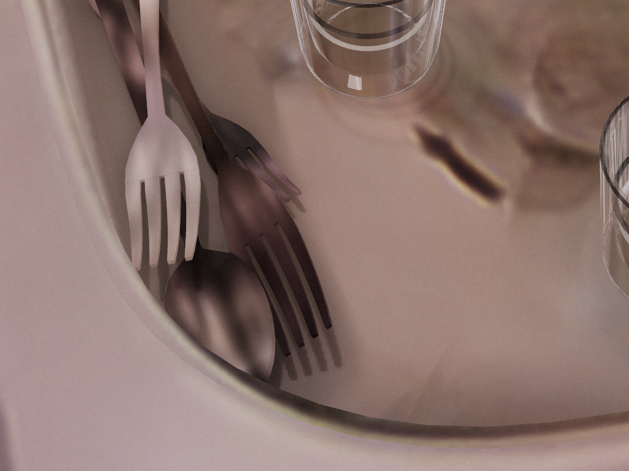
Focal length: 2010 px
camera depth of the dark metal fork @ <243, 216>: 663 mm
Euclidean distance the spot at pixel <152, 110> to the spot at pixel <51, 64>: 62 mm
Euclidean distance the dark metal fork @ <243, 216> to the bright steel fork @ <163, 146>: 38 mm
farther from lens, the bright steel fork @ <163, 146> or the spot at pixel <430, 459>: the bright steel fork @ <163, 146>
depth at the spot at pixel <152, 110>: 679 mm
